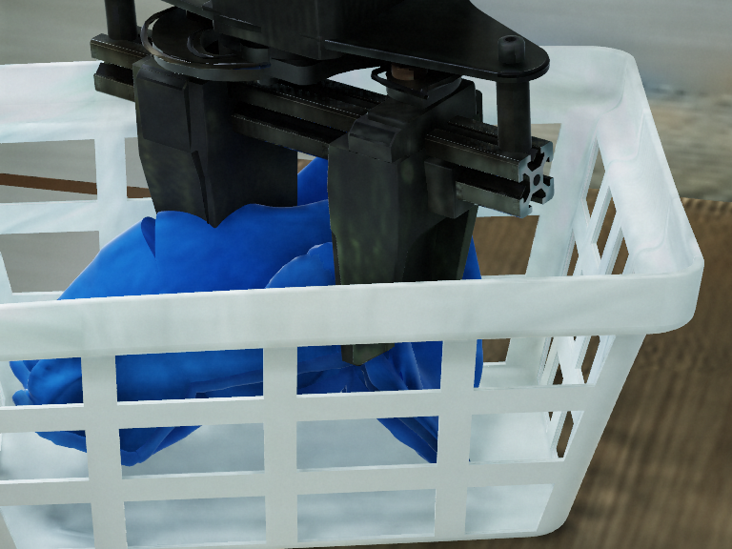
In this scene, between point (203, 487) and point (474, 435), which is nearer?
point (203, 487)

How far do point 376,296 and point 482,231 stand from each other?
159mm

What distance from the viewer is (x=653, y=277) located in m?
0.50

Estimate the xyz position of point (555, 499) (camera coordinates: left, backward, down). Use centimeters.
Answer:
(-3.5, -54.2, 4.1)

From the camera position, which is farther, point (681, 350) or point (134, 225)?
point (681, 350)

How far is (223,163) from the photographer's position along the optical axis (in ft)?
1.78

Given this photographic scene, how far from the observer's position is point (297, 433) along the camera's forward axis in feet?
1.90

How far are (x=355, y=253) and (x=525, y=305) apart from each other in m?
0.04

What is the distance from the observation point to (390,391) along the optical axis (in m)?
0.52

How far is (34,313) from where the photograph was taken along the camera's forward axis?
1.636 feet

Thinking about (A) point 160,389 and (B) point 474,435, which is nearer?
(A) point 160,389

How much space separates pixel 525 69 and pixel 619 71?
3.74 inches

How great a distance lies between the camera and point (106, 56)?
0.56 metres

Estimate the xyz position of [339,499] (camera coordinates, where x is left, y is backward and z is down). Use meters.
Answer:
(0.005, -0.559, 0.042)

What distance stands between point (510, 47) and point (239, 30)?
0.05 metres

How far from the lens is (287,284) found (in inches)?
20.94

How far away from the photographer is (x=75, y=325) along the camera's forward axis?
0.50 meters
